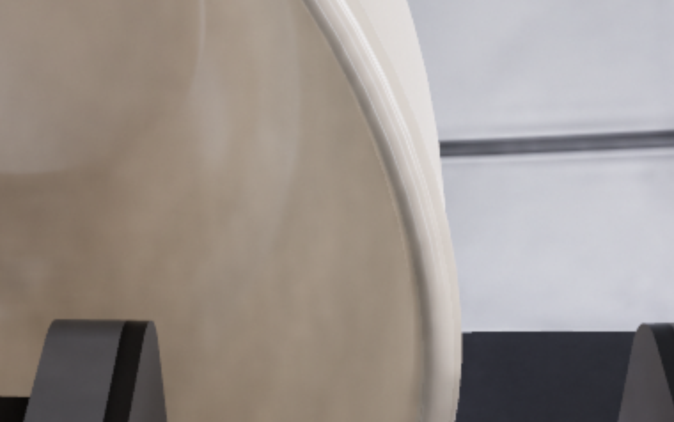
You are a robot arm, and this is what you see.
**From where this photo was taken, how far away is point (x=376, y=94)? Use centimetres.**
It's 8.0 cm away.

**What's the range from the camera to point (x=151, y=247)? Use centimetres.**
Roughly 15.2 cm.

**4 cm: is point (x=109, y=369) farther than that from the camera?**
Yes

**Give an estimate of the distance between point (x=151, y=247) and point (x=249, y=394). Use centimetres.**
Roughly 2.2 cm in a straight line.

